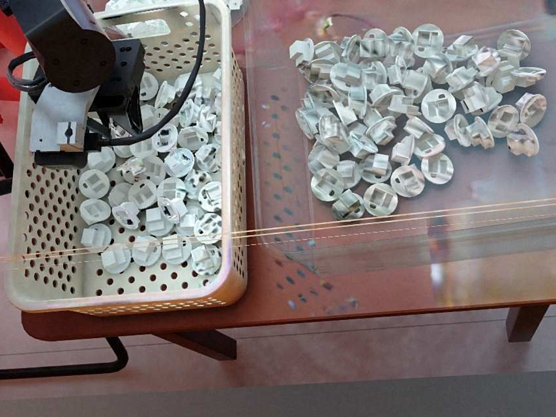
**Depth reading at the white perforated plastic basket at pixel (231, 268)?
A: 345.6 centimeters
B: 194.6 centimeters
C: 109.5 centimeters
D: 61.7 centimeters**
D

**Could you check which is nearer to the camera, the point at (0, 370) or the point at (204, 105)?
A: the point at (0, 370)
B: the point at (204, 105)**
B

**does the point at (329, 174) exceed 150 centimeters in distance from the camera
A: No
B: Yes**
A

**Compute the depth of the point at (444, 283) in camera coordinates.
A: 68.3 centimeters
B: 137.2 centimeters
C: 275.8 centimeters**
A

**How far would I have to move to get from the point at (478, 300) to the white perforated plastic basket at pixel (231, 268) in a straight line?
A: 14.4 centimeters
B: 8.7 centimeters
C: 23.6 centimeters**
C

